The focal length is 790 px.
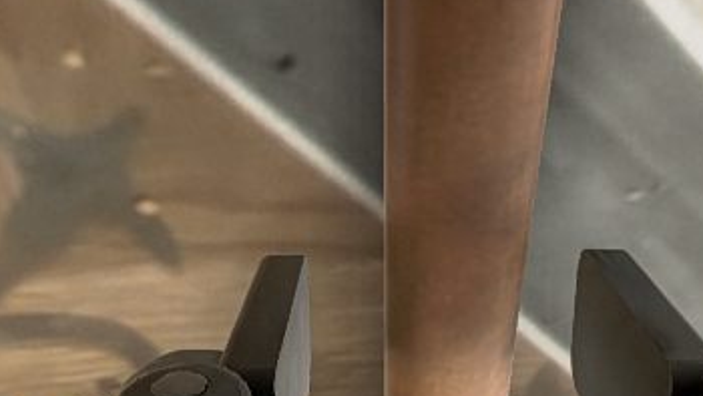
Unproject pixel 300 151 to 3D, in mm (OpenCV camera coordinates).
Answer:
(-8, -7, 121)

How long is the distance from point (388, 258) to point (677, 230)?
0.164 feet

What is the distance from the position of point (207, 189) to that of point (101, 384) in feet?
0.159

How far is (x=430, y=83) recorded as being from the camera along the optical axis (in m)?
0.095

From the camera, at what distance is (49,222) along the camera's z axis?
12.9 cm

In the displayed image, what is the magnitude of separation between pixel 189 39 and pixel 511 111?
0.047m

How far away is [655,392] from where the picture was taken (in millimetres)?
82

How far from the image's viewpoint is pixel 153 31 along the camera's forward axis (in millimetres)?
112

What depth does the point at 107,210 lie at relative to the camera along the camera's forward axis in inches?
5.01

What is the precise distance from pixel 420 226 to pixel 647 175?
4.1 cm

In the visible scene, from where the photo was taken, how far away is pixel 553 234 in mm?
128

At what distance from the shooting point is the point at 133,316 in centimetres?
13.8

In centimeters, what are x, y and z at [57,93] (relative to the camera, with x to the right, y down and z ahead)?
(-4.3, -1.5, 11.7)

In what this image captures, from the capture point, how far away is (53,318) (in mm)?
139

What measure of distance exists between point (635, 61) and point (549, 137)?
0.016 metres

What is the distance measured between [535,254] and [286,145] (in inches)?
1.77

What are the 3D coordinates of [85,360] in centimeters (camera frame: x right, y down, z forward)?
(-4.8, 3.0, 14.4)

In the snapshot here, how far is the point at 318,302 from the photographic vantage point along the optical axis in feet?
0.446
